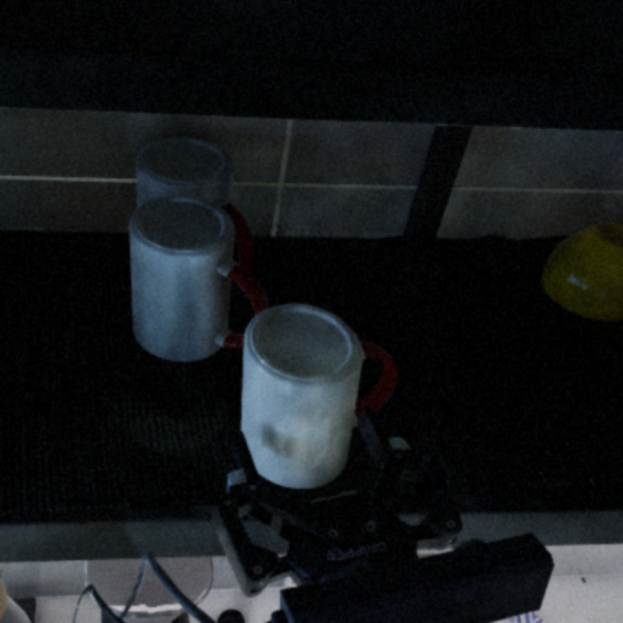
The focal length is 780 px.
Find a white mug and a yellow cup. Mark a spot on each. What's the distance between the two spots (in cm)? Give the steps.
White mug: pixel (195, 267), depth ≈ 57.2 cm
Yellow cup: pixel (589, 259), depth ≈ 70.5 cm
Gap across the image ≈ 35.2 cm
Depth gap = 70.5 - 57.2 = 13.3 cm
Distance = √(gap across the image² + depth gap²) = √(35.2² + 13.3²) = 37.6 cm
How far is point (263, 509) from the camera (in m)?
0.504
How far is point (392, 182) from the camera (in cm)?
74.7
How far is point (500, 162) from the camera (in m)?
0.741
